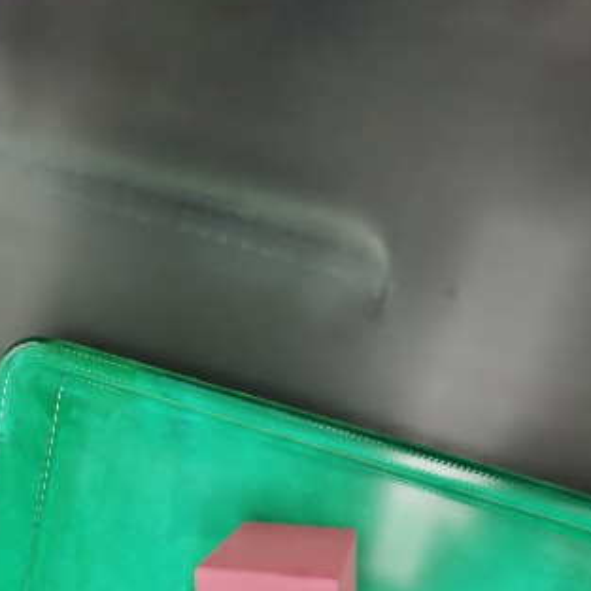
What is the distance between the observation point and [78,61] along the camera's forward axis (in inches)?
11.19

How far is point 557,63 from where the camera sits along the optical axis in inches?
8.76

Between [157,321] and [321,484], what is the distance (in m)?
0.122

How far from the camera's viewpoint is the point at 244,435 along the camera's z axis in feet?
0.737

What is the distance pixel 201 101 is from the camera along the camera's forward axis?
263 millimetres

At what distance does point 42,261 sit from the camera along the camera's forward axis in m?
0.273

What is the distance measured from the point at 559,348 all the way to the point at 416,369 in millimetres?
62

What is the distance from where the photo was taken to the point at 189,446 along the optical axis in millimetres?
231

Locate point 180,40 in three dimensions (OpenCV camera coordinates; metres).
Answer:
(-0.056, -0.115, 0.270)

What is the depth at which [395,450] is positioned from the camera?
180 mm

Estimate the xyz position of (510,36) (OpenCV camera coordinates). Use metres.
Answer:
(0.092, -0.100, 0.229)

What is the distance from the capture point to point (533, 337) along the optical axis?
20.3cm

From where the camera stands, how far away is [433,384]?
210 mm

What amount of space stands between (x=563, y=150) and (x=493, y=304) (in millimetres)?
68

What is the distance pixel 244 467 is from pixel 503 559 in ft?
0.434

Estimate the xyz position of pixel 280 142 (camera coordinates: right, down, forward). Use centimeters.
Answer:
(-0.7, -6.4, 24.8)
